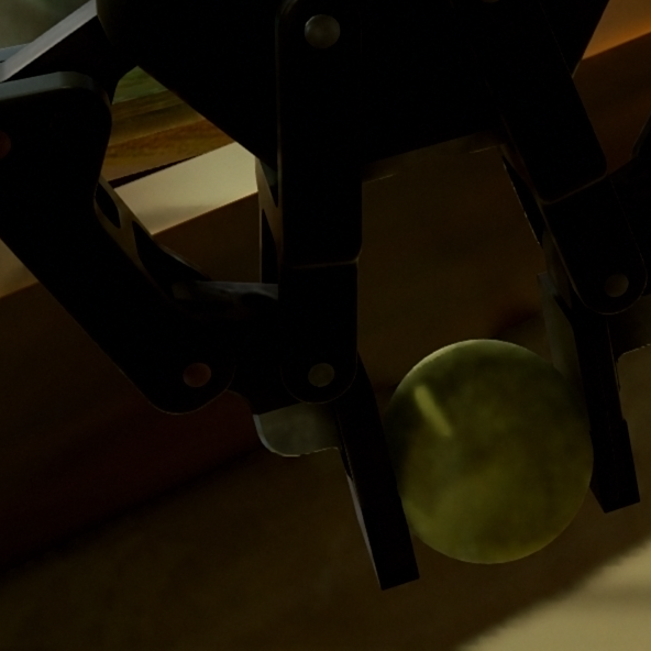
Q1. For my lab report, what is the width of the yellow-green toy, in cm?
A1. 3.3 centimeters.

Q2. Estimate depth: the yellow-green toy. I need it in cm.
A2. 26.1 centimeters.

